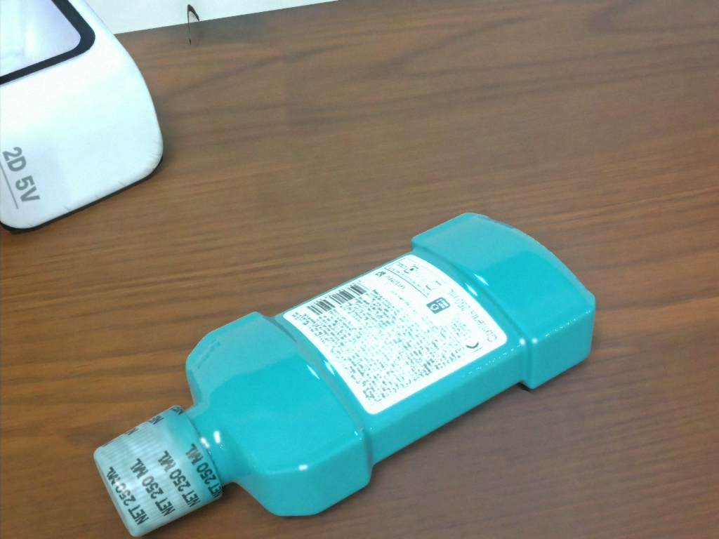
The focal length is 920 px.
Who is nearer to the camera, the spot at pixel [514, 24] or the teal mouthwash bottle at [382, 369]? The teal mouthwash bottle at [382, 369].
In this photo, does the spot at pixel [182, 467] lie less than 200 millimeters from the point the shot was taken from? No.
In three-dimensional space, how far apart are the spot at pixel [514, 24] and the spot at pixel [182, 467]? 380 millimeters.
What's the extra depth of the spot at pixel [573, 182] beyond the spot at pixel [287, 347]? 123 millimeters.
